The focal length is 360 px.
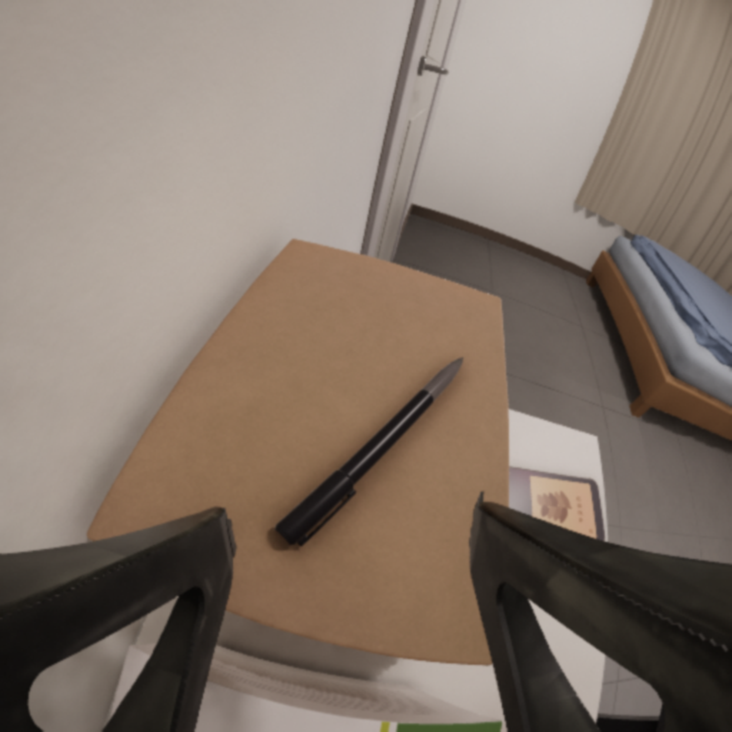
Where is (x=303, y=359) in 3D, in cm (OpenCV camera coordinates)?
(-3.4, -0.4, 19.5)

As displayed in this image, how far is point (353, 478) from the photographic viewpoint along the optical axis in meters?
0.147

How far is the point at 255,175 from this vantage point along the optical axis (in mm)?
203

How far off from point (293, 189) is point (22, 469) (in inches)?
10.83

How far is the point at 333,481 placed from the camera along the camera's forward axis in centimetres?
14.3

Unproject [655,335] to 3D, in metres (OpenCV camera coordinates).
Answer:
(1.447, -0.154, 1.383)

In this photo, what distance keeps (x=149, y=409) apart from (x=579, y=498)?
15.18 inches

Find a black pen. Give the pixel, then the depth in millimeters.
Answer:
(415,409), 175 millimeters

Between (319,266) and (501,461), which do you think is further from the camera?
(319,266)

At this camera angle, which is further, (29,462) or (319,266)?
(319,266)

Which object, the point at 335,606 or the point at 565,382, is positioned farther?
the point at 565,382

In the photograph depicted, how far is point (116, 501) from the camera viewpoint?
12.3 centimetres

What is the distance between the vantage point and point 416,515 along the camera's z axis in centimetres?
14.8

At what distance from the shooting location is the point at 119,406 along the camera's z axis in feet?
0.471

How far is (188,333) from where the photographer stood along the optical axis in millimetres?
193

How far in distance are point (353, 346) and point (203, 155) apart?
13.4 cm

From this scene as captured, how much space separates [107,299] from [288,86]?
0.600 ft

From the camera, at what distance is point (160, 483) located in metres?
0.134
